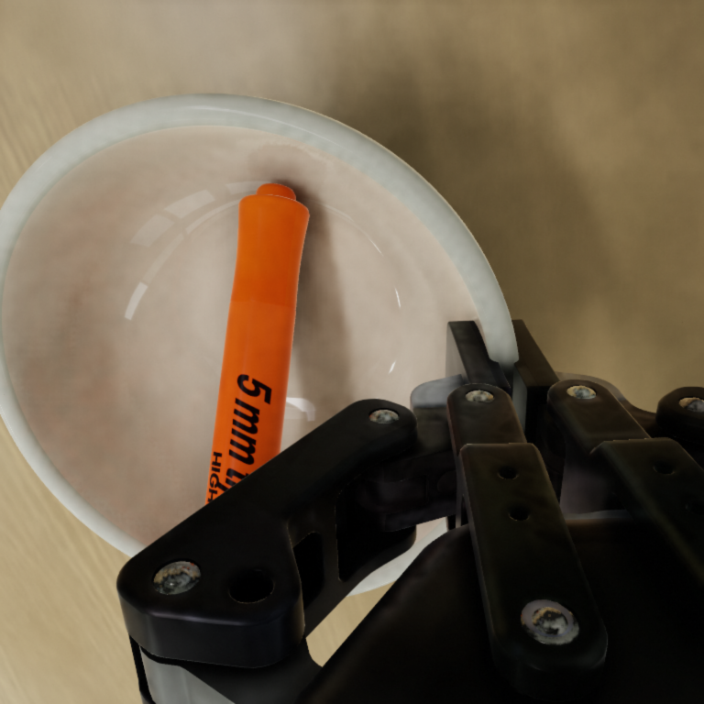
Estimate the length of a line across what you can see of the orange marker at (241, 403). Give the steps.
Real span ≈ 1.8 cm
Endpoints: (217, 401), (285, 409)
Span in the image = √((285 - 217)² + (409 - 401)²) = 68 px
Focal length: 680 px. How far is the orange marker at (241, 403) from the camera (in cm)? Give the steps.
Depth = focal length · real span / span in the image = 680 · 1.8 / 68 = 18.0 cm
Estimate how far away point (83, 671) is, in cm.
35.0
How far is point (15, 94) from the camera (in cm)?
23.2
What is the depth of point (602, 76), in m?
0.202
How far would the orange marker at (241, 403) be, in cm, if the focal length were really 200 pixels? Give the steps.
Depth = focal length · real span / span in the image = 200 · 1.8 / 68 = 5.3 cm
